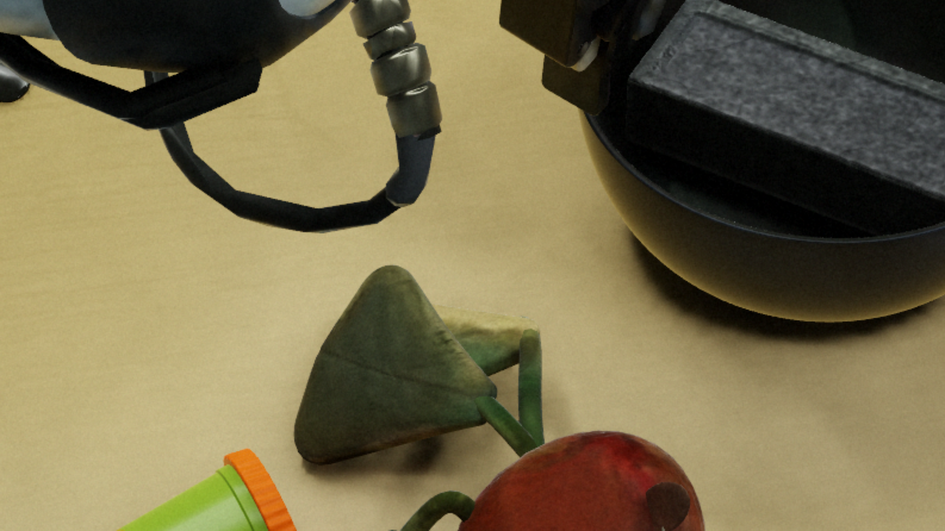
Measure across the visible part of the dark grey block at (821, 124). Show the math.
True span ≈ 5.7 cm
Edge pixels: (792, 204), (849, 50)
Span in the image = √((849 − 792)² + (204 − 50)²) = 164 px
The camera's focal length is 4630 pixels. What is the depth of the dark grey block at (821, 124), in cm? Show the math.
Depth = focal length × true span / span in the image = 4630 × 5.7 / 164 = 160.9 cm
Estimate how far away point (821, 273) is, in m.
1.510
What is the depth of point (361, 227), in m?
1.594
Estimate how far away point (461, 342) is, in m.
1.517
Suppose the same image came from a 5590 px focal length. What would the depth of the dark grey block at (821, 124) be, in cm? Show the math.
Depth = focal length × true span / span in the image = 5590 × 5.7 / 164 = 194.3 cm
